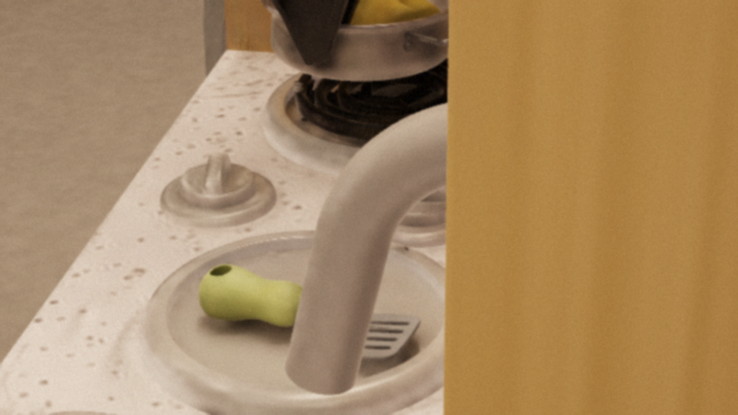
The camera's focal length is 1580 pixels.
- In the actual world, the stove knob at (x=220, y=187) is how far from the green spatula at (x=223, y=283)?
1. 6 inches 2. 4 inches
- 2
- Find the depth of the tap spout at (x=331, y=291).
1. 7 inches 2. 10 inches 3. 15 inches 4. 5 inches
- 3
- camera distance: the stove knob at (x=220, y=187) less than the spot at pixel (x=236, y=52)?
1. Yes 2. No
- 1
